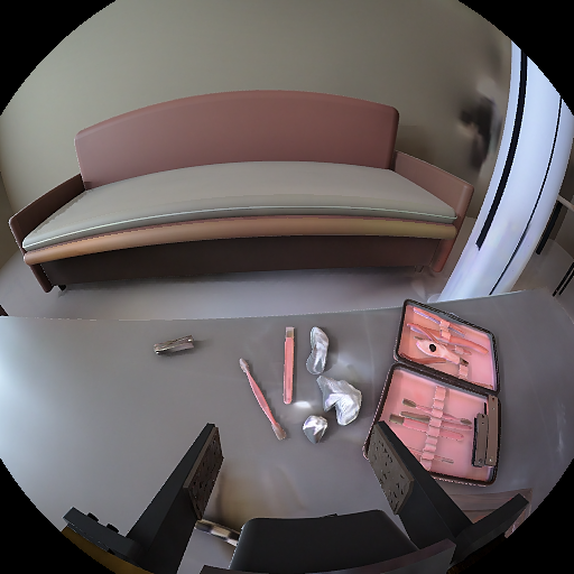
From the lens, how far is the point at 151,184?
868 mm

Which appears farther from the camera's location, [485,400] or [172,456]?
[485,400]

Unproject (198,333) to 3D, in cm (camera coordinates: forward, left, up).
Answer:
(23.7, 9.7, -5.1)

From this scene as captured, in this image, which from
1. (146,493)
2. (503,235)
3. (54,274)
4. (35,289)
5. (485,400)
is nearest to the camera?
(146,493)

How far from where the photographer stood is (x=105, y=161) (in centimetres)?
93.7

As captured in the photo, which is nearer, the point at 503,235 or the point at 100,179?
the point at 503,235

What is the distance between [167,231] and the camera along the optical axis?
26.32 inches

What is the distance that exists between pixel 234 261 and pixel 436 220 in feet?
2.759

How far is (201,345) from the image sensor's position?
0.738 ft

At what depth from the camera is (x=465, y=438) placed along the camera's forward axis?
0.138m

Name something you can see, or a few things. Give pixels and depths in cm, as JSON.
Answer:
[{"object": "narrow crumpled white tissue", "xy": [322, 342], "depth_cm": 22.5}, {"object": "small silver nail clipper", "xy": [166, 349], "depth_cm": 20.7}, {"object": "small crumpled whitish scrap", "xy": [316, 425], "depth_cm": 16.1}, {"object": "large silver nail clipper", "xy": [493, 423], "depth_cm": 13.4}, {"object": "pink cuticle nipper", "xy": [437, 350], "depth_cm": 21.2}, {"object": "pink manicure case", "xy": [450, 378], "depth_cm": 18.3}]

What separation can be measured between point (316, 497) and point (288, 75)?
186.6cm

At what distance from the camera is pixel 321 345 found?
8.69 inches

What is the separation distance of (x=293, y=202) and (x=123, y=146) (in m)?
1.122

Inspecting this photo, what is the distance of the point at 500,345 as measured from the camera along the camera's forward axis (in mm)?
219

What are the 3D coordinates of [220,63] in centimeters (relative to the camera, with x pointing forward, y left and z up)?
(97.2, 44.6, 149.7)

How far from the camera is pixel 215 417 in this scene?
17.0 cm

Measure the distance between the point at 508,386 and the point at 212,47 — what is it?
201.4 cm
